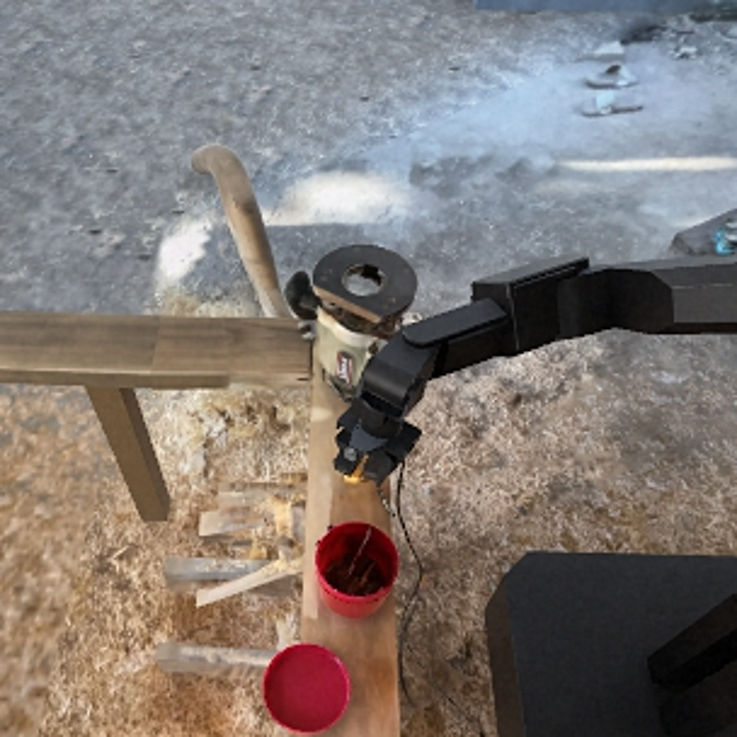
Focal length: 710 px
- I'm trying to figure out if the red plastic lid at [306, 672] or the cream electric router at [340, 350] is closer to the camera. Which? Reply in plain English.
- Comparing the red plastic lid at [306, 672] with the cream electric router at [340, 350], the nearer to the camera is the red plastic lid.
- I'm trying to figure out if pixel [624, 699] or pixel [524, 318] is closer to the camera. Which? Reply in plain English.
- Comparing pixel [624, 699] with pixel [524, 318], the nearer to the camera is pixel [524, 318].
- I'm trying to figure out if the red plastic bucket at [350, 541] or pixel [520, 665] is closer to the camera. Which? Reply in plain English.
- Comparing the red plastic bucket at [350, 541] with pixel [520, 665], the nearer to the camera is the red plastic bucket at [350, 541].
